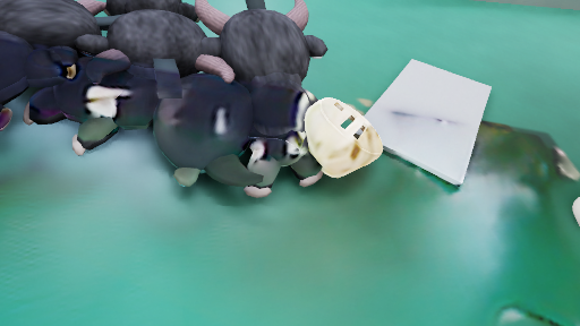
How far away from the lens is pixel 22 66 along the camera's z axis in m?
0.20

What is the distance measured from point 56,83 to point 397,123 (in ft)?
0.79

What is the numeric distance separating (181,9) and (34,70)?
0.12 meters

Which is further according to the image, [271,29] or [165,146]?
[271,29]

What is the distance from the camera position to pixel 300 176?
0.22m

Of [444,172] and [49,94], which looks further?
[444,172]

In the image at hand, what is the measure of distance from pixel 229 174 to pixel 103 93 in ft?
0.31

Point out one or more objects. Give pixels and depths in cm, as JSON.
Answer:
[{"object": "plush bull", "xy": [274, 88], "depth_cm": 22.3}, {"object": "cream cap", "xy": [318, 128], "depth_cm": 21.1}, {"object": "light grey slab", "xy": [427, 106], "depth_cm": 30.4}]

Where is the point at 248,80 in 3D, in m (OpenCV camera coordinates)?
(-0.027, -0.054, 0.228)

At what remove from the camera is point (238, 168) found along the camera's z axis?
20.3cm

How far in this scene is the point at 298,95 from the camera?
226 mm

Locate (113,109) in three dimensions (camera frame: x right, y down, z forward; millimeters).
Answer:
(-110, -33, 217)

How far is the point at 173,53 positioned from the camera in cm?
21.5

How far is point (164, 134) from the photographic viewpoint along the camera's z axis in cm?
20.7

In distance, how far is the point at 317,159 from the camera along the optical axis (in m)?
0.22

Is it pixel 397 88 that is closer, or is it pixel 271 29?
pixel 271 29

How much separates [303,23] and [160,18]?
10.1 centimetres

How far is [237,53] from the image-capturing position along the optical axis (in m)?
0.23
